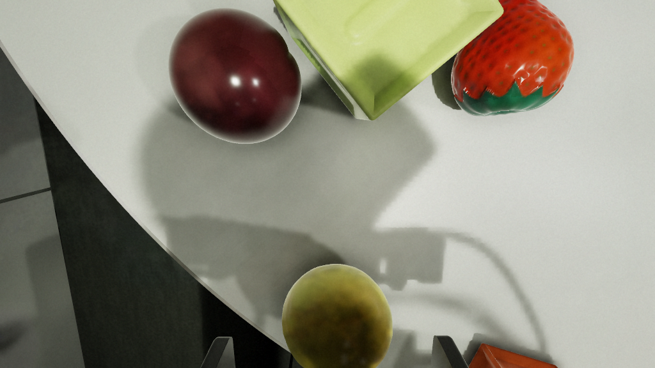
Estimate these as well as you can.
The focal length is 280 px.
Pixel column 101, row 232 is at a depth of 95 cm.
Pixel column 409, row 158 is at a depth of 15 cm.
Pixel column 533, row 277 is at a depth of 17 cm.
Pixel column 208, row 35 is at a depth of 9 cm.
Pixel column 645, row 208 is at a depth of 16 cm.
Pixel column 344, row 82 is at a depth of 9 cm.
